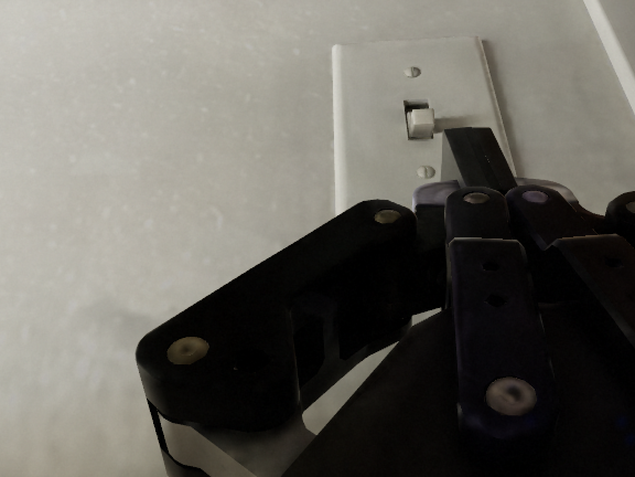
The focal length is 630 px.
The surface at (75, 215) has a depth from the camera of 9.8 inches.
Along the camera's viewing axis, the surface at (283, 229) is 9.3 inches out.
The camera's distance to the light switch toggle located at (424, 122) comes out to 9.5 inches.
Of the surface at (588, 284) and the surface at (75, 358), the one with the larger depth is the surface at (75, 358).
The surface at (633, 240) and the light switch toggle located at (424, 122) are 5.4 inches apart.
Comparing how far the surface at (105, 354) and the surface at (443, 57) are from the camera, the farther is the surface at (443, 57).
